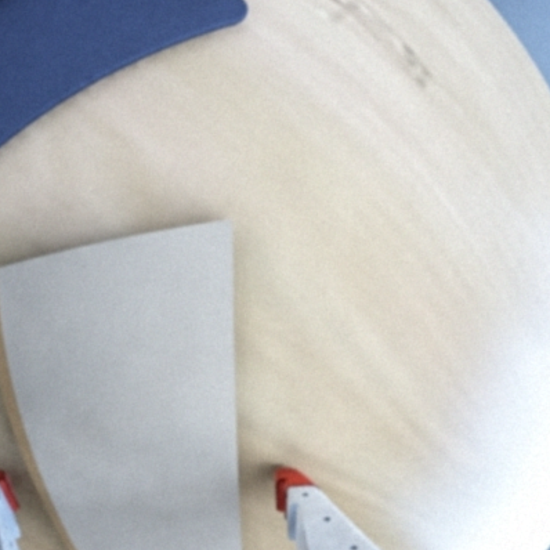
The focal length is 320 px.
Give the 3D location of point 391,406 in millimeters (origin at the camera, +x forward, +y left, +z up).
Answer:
(88, -37, -40)

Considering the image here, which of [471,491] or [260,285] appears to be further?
[471,491]

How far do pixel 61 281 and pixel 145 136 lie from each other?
0.038 m

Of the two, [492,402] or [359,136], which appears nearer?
[359,136]

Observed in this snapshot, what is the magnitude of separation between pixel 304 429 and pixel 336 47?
0.362 ft

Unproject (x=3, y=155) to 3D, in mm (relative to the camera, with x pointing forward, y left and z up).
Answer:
(54, 66, 31)

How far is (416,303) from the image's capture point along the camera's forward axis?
0.288 ft

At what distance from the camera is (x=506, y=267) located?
0.332ft

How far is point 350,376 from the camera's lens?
0.271 ft

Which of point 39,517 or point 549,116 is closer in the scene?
point 39,517

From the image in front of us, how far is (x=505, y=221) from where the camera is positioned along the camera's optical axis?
100 millimetres

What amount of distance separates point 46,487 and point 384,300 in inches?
4.15

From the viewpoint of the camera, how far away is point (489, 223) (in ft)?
0.319

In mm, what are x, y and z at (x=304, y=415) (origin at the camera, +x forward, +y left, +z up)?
(79, -8, -37)

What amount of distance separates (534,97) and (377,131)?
125mm

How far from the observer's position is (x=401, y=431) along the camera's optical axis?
3.54 inches

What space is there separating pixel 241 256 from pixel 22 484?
9.3 centimetres

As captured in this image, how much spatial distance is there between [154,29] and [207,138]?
0.035 metres

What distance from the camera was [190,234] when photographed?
2.47 inches

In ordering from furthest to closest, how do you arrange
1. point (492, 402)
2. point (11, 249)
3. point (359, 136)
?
point (492, 402), point (359, 136), point (11, 249)

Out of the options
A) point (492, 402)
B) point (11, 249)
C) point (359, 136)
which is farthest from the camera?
point (492, 402)

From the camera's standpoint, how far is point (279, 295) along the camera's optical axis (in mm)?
76

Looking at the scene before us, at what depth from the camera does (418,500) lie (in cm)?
9.7
